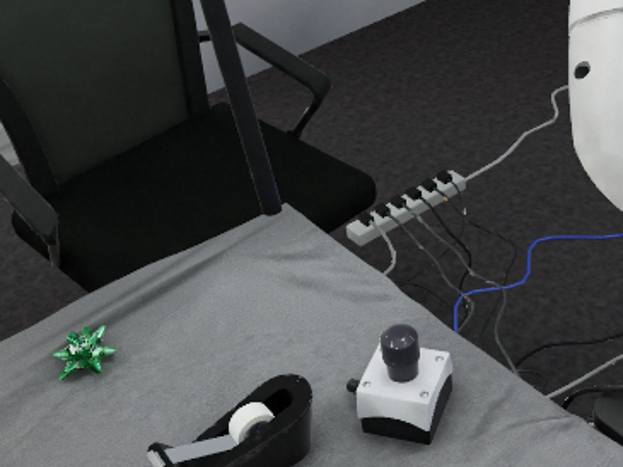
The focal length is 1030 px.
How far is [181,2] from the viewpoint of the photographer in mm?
1937

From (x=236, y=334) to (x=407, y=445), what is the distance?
25.6 centimetres

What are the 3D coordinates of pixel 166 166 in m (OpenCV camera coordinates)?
(-0.268, -0.125, 1.943)

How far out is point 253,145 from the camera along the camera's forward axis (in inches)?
48.83

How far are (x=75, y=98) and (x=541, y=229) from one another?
42.75 inches

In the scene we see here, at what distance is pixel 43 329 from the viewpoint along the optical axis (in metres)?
1.198

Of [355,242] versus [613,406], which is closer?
[613,406]

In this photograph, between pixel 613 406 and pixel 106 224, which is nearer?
pixel 613 406

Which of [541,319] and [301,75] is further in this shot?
[541,319]

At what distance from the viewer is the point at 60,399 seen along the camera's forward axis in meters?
1.099

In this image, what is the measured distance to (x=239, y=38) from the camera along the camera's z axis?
1.960m

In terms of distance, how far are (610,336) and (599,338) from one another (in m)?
0.022

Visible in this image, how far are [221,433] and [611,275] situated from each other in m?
1.437

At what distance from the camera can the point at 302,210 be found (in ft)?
5.791

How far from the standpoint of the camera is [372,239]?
2.416m

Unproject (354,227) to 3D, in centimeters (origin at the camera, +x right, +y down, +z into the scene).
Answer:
(10.1, -1.4, 241.1)

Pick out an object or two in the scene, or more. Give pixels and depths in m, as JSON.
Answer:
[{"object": "emergency stop box", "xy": [396, 408], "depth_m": 0.953}, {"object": "black tape dispenser", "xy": [234, 466], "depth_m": 0.936}]

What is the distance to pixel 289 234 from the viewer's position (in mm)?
1273
